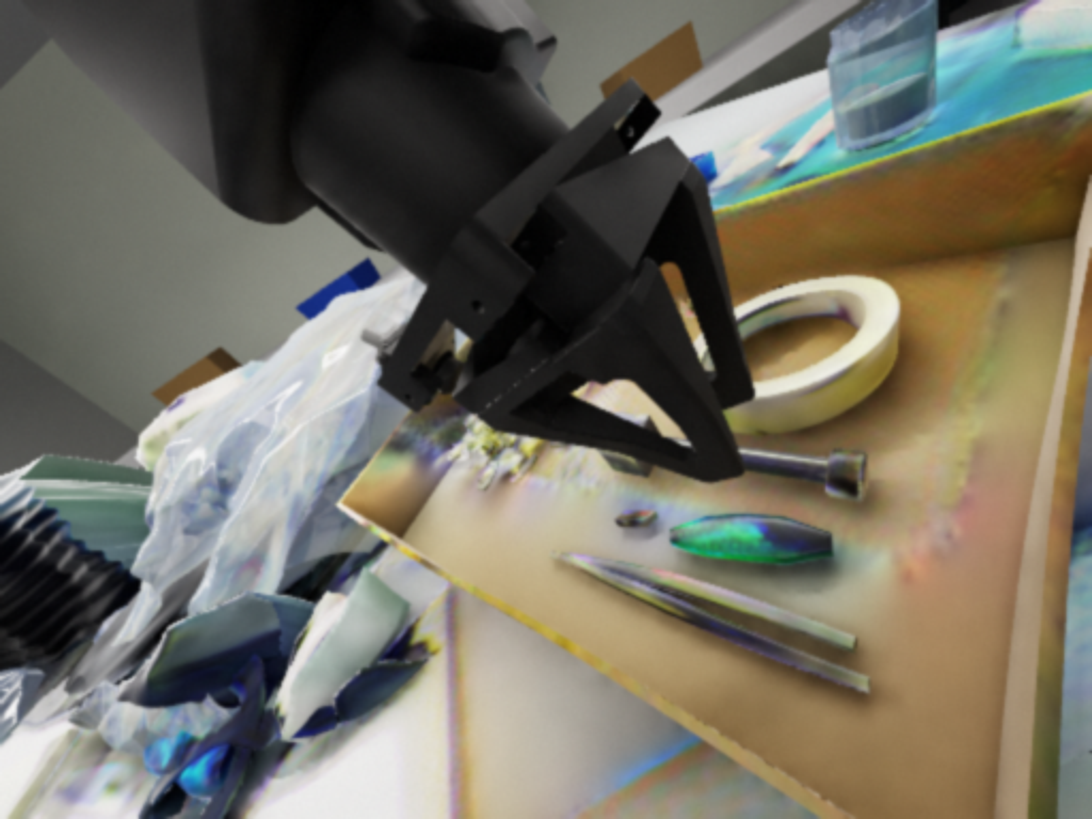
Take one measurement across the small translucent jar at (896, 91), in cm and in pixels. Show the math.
True size ~ 9.7 cm
Edges: (869, 40), (914, 125)
Size in pixels = sqrt((914 - 869)**2 + (125 - 40)**2) = 96 px
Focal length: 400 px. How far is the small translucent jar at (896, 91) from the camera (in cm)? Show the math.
Distance from the camera = focal length * true size / size in pixels = 400 * 9.7 / 96 = 40.4 cm
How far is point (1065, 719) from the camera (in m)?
0.111
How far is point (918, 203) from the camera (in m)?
0.198
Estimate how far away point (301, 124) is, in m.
0.084
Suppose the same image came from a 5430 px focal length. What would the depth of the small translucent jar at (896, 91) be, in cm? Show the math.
Distance from the camera = focal length * true size / size in pixels = 5430 * 9.7 / 96 = 548.7 cm
